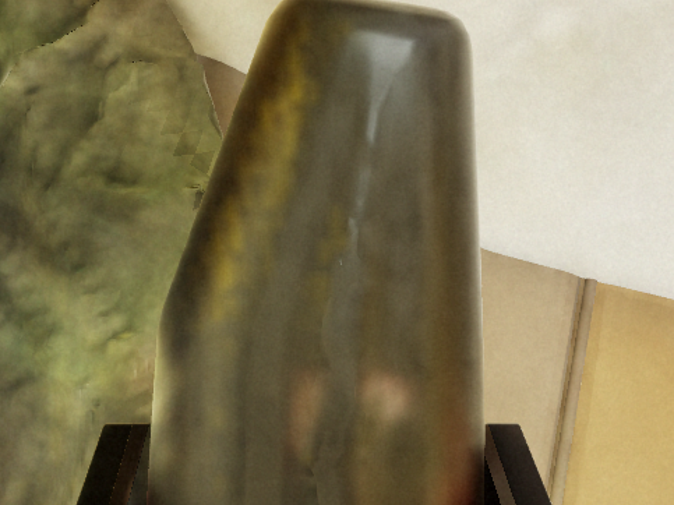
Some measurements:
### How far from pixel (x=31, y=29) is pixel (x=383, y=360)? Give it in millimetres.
259

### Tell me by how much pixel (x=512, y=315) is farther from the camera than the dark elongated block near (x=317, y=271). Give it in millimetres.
264

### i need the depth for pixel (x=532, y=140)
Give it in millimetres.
335

